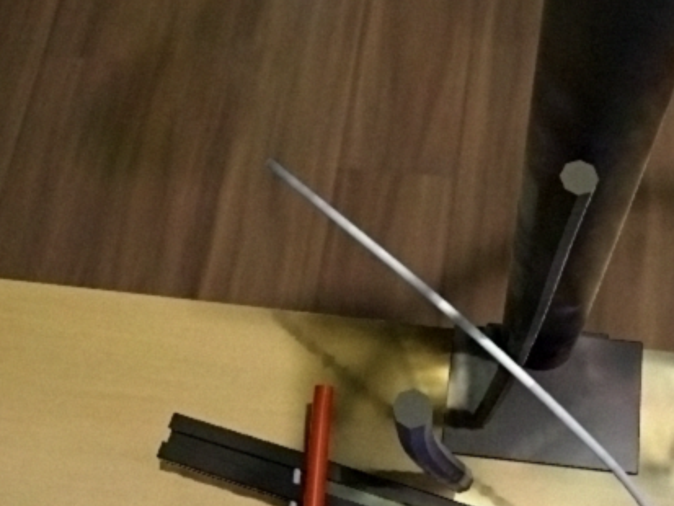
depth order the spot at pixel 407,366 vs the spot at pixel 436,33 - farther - the spot at pixel 436,33
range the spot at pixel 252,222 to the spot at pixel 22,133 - 36 cm
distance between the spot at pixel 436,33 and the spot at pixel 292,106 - 23 cm
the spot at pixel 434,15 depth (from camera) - 138 cm
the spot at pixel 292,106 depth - 136 cm
